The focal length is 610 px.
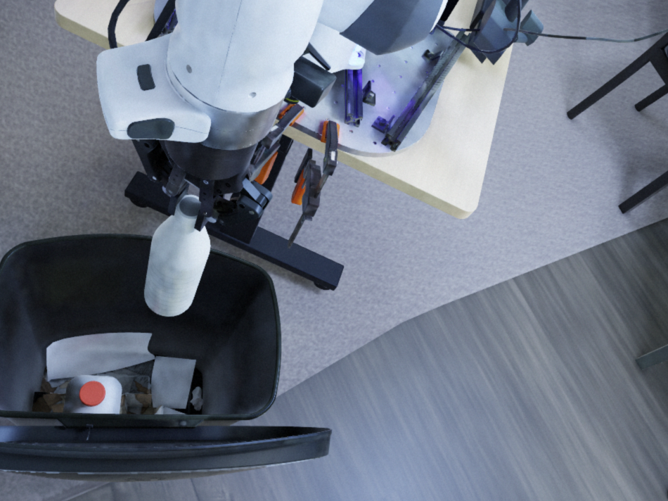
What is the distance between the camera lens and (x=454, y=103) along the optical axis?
3.428 feet

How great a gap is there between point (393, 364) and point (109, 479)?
3.670 ft

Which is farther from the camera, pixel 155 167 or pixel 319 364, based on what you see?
pixel 319 364

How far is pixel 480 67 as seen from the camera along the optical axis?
1.11 meters

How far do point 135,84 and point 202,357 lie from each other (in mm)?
956

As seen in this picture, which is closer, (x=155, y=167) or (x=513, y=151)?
(x=155, y=167)

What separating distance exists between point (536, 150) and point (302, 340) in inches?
46.00

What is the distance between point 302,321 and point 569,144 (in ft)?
4.26

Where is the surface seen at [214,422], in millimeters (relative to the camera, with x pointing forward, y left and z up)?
(913, 178, -257)

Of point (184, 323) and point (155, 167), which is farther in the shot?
point (184, 323)

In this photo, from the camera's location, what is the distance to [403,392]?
1.58 meters

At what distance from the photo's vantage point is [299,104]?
912mm

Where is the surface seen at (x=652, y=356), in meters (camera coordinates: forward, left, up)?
(1.812, -0.954, -0.316)

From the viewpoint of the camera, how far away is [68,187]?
5.050ft

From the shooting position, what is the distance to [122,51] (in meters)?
0.43

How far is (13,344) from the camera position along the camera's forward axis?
944mm

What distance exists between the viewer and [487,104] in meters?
1.07
